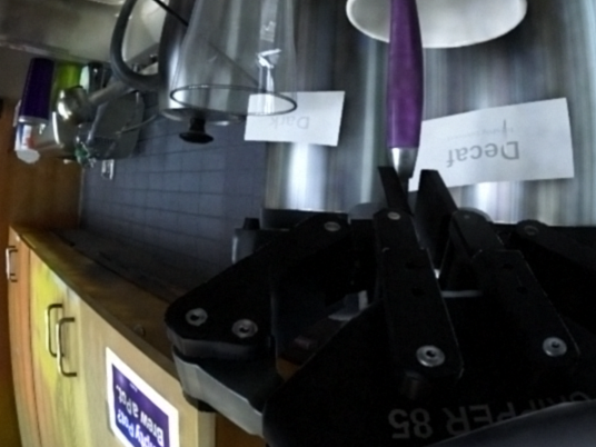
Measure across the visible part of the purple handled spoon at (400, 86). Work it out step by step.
True size ≈ 1.4 cm
Opposite edges: (387, 86), (423, 86)
Size in pixels = 423 − 387 = 36 px
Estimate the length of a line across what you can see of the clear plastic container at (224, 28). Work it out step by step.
True size ≈ 7.5 cm
Opposite edges: (187, 28), (293, 28)
Size in pixels = 293 − 187 = 106 px
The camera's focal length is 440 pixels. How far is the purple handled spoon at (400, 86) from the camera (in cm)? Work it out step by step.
Depth = focal length × true size ÷ size in pixels = 440 × 1.4 ÷ 36 = 17.1 cm
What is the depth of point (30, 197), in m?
1.491
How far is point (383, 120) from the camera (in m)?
0.347
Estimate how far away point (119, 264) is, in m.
0.892
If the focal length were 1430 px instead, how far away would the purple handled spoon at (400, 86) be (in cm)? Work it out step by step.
Depth = focal length × true size ÷ size in pixels = 1430 × 1.4 ÷ 36 = 55.6 cm
